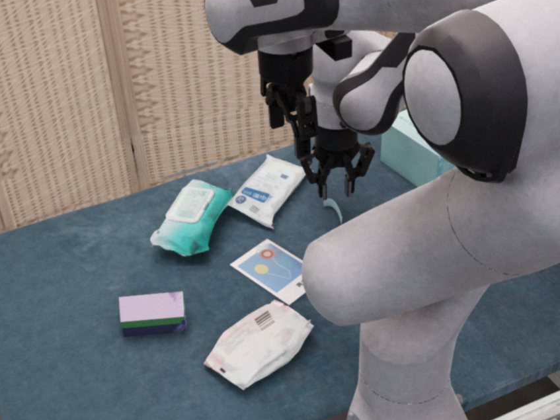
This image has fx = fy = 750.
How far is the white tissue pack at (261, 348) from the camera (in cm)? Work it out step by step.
Physical span ≈ 9.9 cm
Endpoints: (241, 319), (276, 369)
Span in the image = √((276 − 241)² + (369 − 319)²) = 61 px
Distance = focal length × physical span / span in the image = 750 × 9.9 / 61 = 121.7 cm
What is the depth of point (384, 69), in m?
1.053
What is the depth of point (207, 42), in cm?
206.2
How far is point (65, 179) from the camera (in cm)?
201.0
